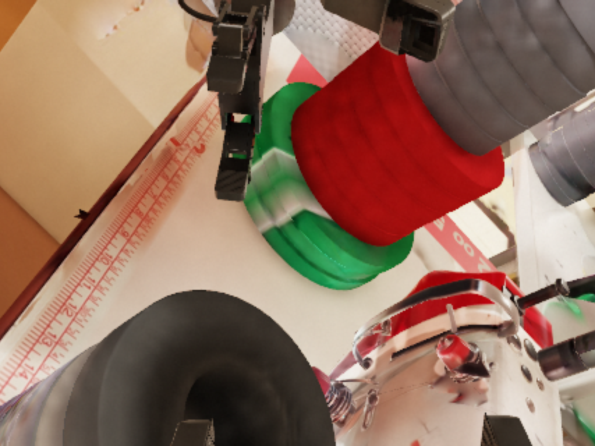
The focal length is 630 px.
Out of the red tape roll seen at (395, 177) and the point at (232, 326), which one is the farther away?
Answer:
The red tape roll seen at (395, 177).
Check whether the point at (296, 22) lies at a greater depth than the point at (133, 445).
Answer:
Yes.
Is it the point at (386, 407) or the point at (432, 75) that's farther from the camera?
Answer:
The point at (432, 75).
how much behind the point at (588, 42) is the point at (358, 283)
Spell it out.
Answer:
Eighteen centimetres.
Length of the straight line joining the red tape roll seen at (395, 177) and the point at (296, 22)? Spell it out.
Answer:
Thirty-eight centimetres.
